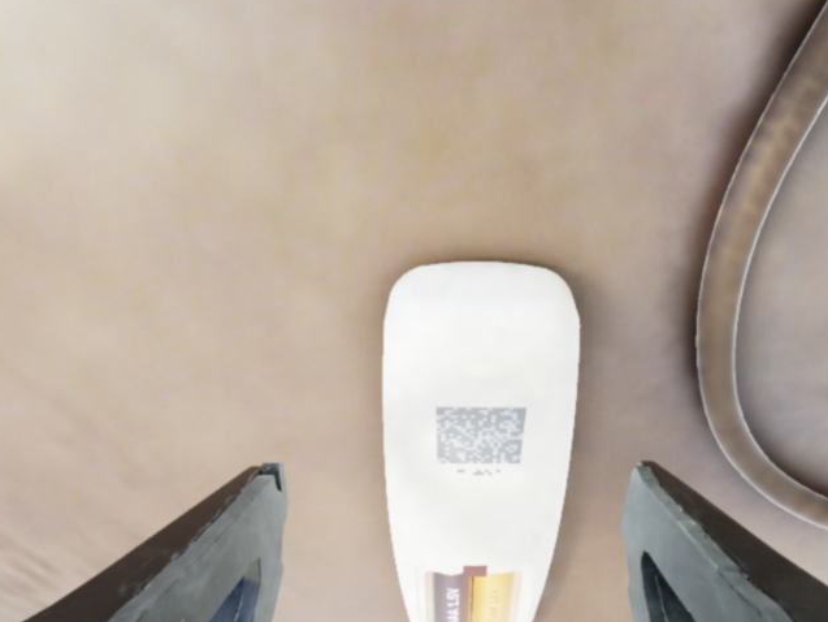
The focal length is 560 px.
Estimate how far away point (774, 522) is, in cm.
15.3
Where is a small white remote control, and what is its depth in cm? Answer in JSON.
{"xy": [515, 392], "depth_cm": 9.9}
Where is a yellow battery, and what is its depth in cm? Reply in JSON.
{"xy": [485, 601], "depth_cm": 14.2}
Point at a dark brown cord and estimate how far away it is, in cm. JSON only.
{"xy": [737, 221], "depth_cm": 9.5}
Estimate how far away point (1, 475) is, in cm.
13.5
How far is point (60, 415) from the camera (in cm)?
12.5
